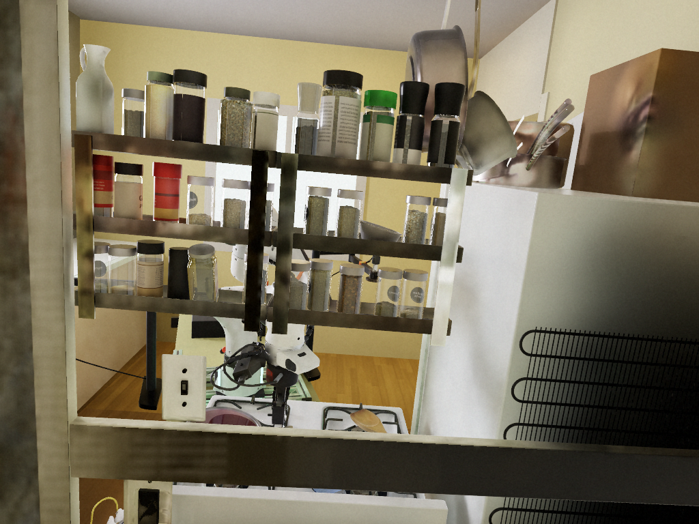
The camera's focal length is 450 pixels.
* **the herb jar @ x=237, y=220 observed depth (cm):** 72.8
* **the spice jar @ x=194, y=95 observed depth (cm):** 70.2
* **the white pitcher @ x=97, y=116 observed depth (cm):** 68.9
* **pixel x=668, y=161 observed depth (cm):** 105.4
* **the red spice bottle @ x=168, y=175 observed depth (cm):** 72.3
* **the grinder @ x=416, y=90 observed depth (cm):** 71.9
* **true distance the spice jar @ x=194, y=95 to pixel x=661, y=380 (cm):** 95.8
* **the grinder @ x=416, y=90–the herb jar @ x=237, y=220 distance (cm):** 35.0
